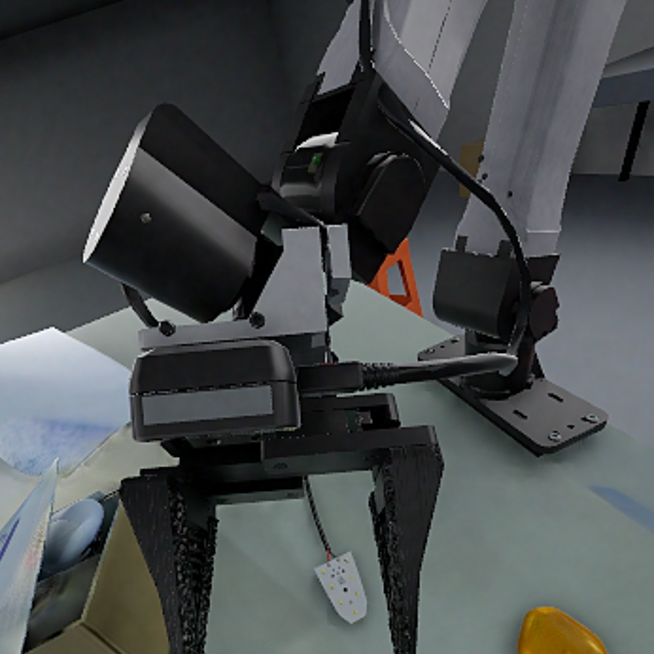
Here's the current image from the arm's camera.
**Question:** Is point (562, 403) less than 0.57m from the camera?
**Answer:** yes

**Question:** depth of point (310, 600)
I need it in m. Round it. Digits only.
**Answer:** 0.23

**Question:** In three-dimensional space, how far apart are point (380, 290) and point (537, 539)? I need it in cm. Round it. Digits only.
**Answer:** 143

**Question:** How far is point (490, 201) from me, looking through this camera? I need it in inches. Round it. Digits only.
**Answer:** 8

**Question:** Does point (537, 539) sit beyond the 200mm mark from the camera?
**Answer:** yes

